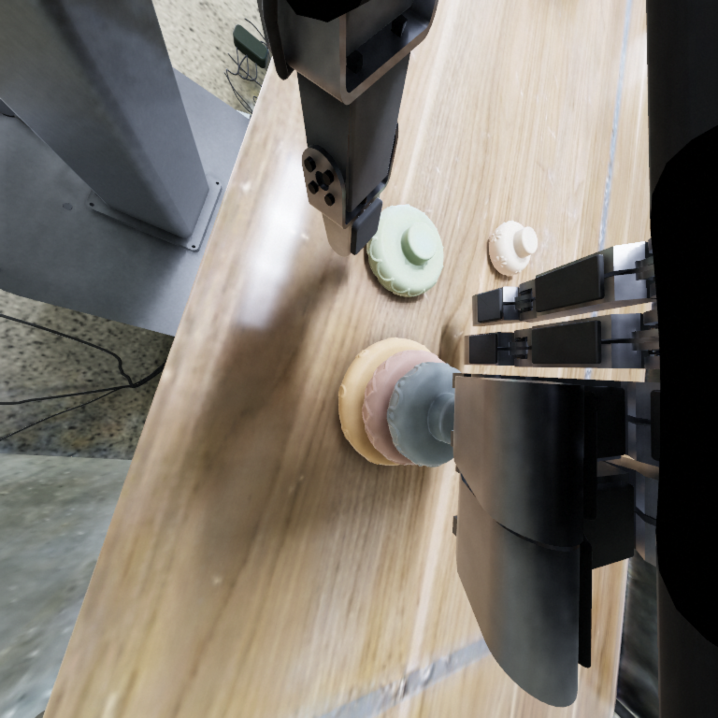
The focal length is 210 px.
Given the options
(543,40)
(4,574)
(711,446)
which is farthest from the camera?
(4,574)

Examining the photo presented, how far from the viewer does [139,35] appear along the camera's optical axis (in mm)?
222

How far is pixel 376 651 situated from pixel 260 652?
0.093 m

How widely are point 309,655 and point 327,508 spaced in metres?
0.095

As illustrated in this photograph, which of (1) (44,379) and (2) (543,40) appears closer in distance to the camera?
(2) (543,40)

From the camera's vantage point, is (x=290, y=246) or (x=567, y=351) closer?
(x=567, y=351)

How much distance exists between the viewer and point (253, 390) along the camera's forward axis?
0.124m

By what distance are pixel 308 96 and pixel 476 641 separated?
410 mm

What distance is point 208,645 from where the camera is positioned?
11.5cm

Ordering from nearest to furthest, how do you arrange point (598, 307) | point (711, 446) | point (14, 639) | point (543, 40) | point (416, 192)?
point (711, 446) < point (598, 307) < point (416, 192) < point (543, 40) < point (14, 639)

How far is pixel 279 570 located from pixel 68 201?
0.700 meters

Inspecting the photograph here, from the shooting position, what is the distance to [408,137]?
171 millimetres

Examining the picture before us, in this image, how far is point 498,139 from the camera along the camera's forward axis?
0.727ft

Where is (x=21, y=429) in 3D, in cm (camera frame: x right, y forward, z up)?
(-101.9, 63.0, -21.3)

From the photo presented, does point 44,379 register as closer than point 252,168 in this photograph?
No

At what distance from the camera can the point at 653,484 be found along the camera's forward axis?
62 millimetres

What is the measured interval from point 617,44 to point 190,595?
35.01 inches

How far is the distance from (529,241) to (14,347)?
1275mm

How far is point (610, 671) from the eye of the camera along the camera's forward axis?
0.354m

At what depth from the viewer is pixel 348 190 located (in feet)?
0.259

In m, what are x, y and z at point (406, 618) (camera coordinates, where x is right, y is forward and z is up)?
(0.039, 0.172, -0.213)

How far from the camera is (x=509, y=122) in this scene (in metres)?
0.230

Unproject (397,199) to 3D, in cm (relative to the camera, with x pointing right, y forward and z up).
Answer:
(3.1, 16.7, 12.8)
